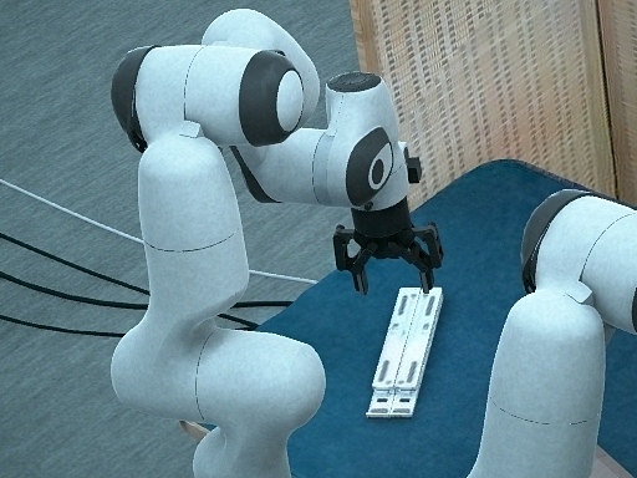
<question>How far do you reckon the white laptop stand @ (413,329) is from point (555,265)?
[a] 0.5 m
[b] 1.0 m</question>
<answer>[b] 1.0 m</answer>
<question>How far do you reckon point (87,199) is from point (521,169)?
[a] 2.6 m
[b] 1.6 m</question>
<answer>[b] 1.6 m</answer>
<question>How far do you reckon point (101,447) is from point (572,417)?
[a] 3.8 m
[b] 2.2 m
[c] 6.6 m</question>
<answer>[b] 2.2 m</answer>
